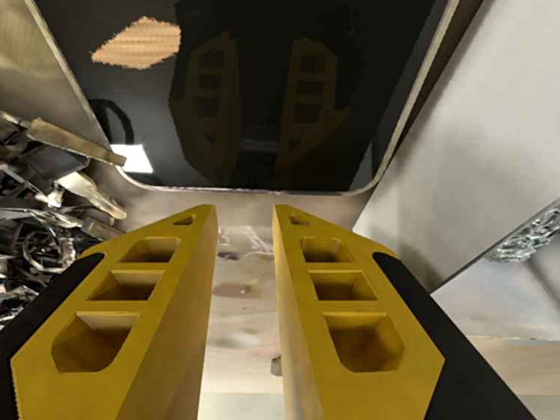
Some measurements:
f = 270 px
Depth check: is the surface at [367, 177] in front of the surface at [492, 296] from the camera's point of view? -> Yep
Measure how far the surface at [433, 279] and the surface at [211, 69] are from each other. -> roughly 3.0 in
Depth estimate for the surface at [211, 69], please. -> I'd say 2.3 in.
How far away does the surface at [433, 279] sit from the point where this was shot? -> Roughly 3.0 in.
What distance is there between the surface at [367, 177] and the surface at [378, 220]? -> It's about 0.9 in.
Roughly how far is the surface at [455, 201] from the surface at [9, 289] in the actual scene? -> It comes to 7.3 in.
I need to know which of the surface at [455, 201] and the surface at [9, 289] is farther from the camera. -> The surface at [9, 289] is further.
